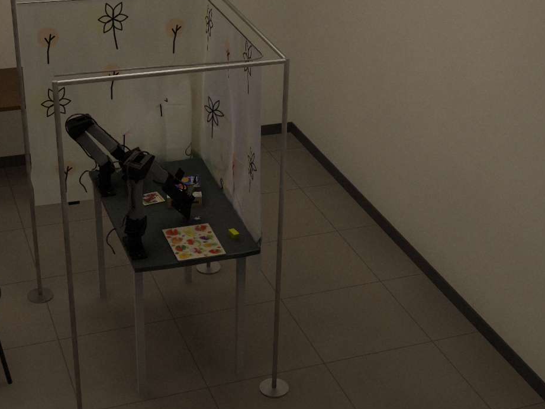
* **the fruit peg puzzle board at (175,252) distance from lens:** 4.4 m
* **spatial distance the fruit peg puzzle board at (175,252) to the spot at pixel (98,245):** 1.0 m
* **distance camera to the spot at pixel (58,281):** 5.5 m
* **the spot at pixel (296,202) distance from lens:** 6.4 m
